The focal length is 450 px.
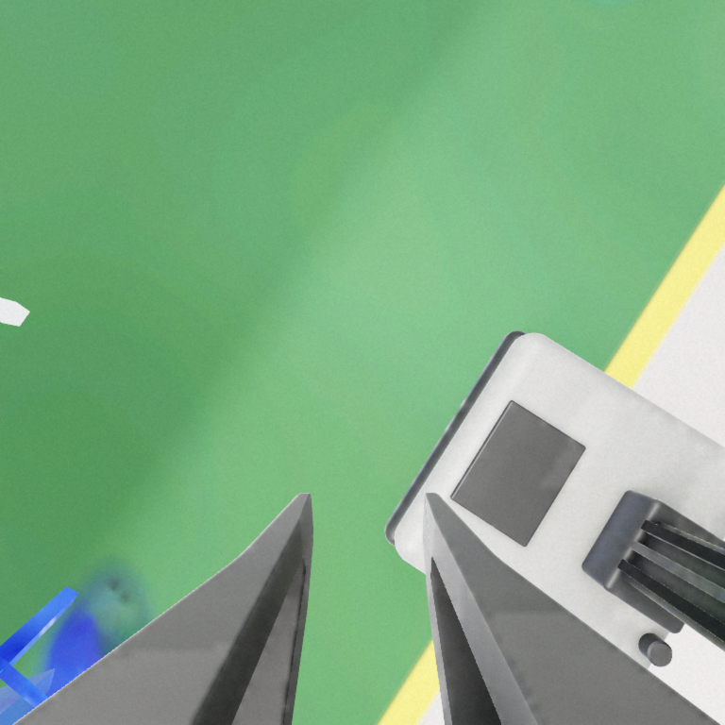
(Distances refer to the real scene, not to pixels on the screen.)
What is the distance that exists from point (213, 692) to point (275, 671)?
4.5 centimetres

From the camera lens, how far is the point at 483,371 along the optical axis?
2.938 feet

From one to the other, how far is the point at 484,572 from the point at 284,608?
1.83 inches

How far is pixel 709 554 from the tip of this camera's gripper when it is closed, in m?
0.62

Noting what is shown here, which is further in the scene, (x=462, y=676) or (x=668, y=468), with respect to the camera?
(x=668, y=468)

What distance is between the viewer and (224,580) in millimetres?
69

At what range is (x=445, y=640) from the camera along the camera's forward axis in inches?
3.55

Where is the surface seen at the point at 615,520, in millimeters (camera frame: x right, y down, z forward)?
(413, 258, 735)

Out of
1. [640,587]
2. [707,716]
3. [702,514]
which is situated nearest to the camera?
[707,716]

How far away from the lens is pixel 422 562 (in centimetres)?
76.5

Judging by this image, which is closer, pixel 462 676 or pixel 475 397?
pixel 462 676

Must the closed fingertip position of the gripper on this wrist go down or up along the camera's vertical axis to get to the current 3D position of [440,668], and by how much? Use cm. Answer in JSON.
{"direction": "down", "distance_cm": 2.4}

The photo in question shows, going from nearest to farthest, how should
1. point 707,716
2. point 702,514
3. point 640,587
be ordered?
point 707,716
point 640,587
point 702,514

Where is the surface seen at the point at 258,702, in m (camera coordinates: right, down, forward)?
(-0.019, 0.063, 0.083)

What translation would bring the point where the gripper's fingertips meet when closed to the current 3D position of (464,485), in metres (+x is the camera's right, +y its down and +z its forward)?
(0.172, 0.171, 0.649)

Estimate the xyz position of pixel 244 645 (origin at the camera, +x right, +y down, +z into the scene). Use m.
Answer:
(-0.015, 0.037, 0.059)

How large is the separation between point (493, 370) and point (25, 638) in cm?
99.6

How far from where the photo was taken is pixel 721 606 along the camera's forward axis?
0.51 m

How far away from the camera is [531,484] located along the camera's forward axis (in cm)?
76.0

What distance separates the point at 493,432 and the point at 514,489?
0.10 metres

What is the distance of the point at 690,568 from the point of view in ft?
1.87

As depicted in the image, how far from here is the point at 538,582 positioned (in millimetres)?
753

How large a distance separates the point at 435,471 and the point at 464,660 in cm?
73.5

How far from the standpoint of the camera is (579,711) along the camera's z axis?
44mm

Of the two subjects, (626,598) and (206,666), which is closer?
(206,666)

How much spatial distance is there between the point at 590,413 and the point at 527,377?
0.12 meters

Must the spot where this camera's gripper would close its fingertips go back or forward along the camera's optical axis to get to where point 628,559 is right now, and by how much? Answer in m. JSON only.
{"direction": "forward", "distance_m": 0.559}
